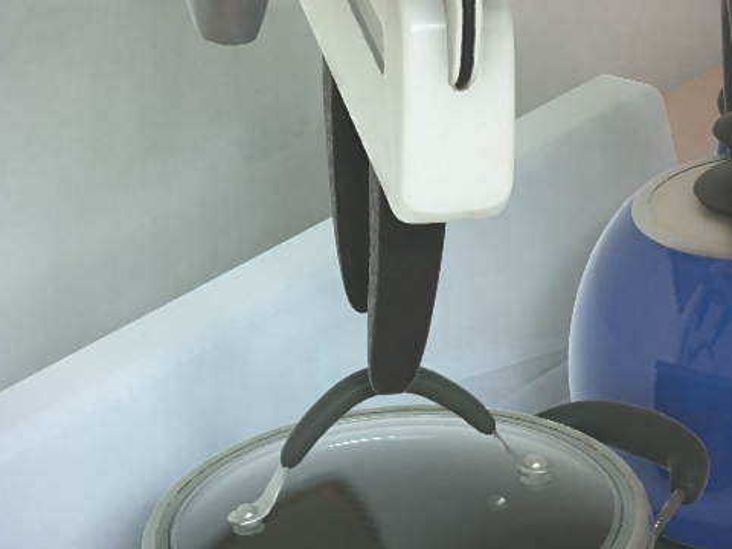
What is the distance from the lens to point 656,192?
147.3 cm

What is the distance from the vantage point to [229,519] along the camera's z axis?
1.297m

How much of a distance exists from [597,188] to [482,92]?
523 mm

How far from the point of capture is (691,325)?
55.74 inches

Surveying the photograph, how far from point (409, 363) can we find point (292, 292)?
277mm

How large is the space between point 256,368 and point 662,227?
0.576ft

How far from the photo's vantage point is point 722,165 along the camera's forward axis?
1.469m

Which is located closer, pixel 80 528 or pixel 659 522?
pixel 659 522

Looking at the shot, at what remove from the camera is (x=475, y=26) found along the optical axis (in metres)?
1.103

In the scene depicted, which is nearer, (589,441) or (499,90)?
(499,90)

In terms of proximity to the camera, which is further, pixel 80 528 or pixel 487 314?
pixel 487 314

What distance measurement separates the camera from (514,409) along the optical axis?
160.7cm

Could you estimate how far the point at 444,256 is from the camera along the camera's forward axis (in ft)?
5.164

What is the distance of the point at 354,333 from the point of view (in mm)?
1539

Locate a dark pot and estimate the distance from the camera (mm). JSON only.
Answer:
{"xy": [665, 435], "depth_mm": 1377}

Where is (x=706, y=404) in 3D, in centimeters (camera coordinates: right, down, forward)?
(12.8, 4.9, 141.6)

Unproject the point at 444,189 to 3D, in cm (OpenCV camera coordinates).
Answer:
(2.4, -2.5, 113.1)

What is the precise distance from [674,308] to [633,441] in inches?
2.45
